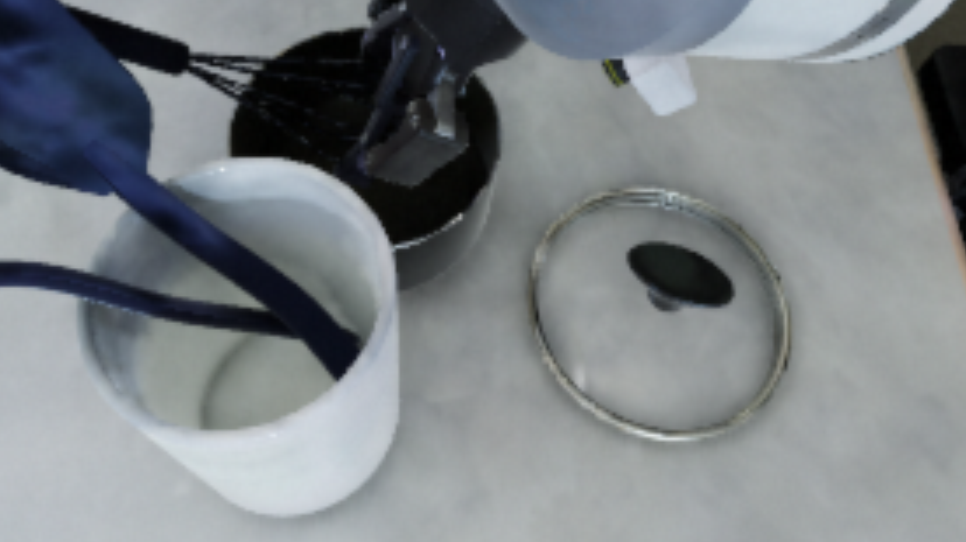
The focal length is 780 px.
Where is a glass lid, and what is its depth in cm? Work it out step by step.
Position in the image: (684, 319)
Edge pixels: (528, 314), (791, 314)
Apparent size = 791 - 528 = 263 px
True size ≈ 17.0 cm
Depth = focal length · true size / apparent size = 780 · 17.0 / 263 = 50.4 cm
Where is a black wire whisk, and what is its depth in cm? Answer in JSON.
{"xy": [166, 54], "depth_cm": 38.5}
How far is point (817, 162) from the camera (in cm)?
58.3
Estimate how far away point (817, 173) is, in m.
0.58
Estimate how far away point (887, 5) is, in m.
0.23
